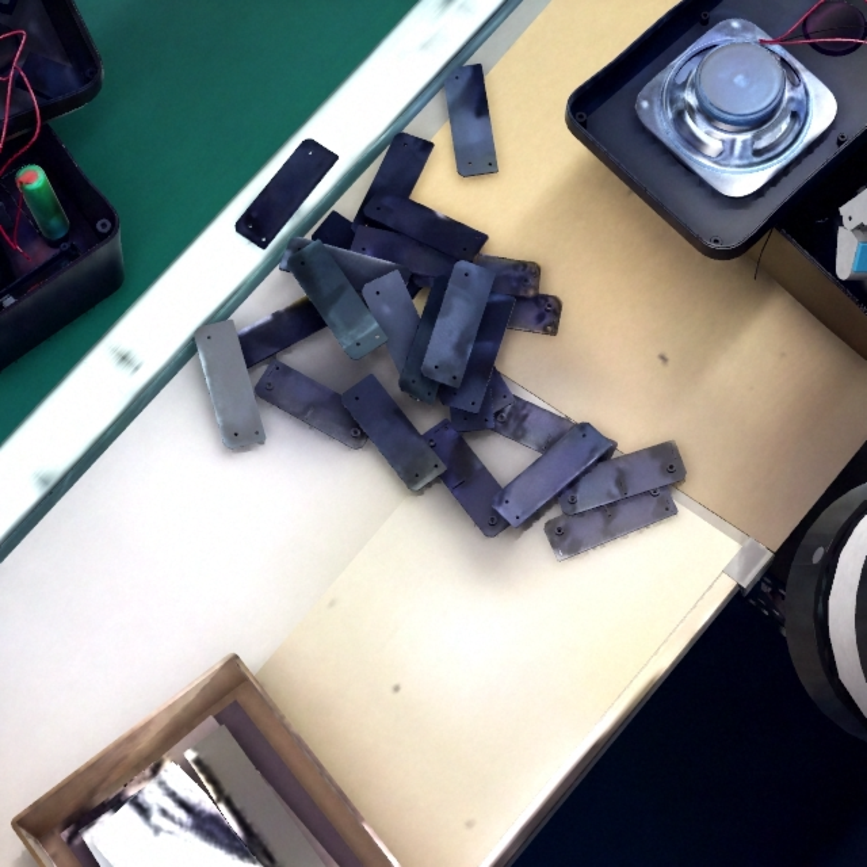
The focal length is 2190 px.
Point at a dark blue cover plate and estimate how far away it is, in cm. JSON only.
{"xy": [447, 240], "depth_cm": 146.3}
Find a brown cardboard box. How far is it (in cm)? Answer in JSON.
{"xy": [182, 715], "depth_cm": 135.6}
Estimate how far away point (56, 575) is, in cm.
142.2
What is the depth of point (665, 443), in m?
1.42
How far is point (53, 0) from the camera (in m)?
1.46
